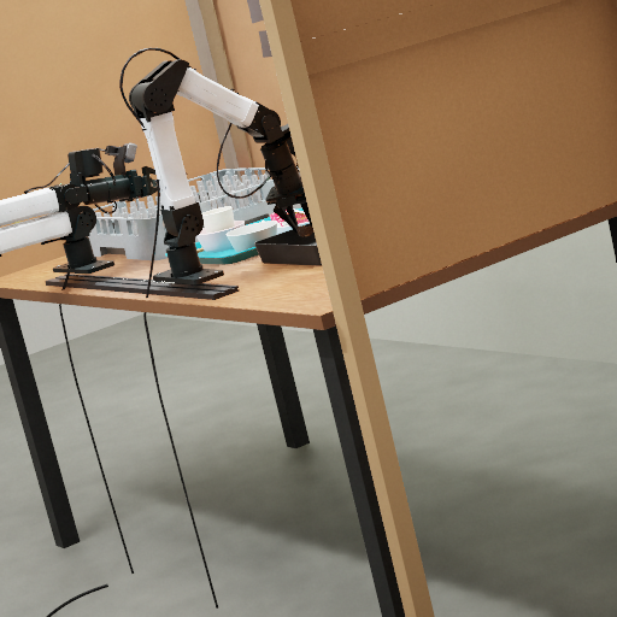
From the lens, the white cup located at (217, 216) is about 12.9ft away.
Measured in 3D, the distance from the white cup located at (217, 216) to pixel (413, 80) is 3.0ft.
Out of pixel (144, 603) and pixel (363, 351), closest to the camera is pixel (363, 351).
Checking pixel (209, 24) against pixel (540, 65), the one with less depth is pixel (540, 65).
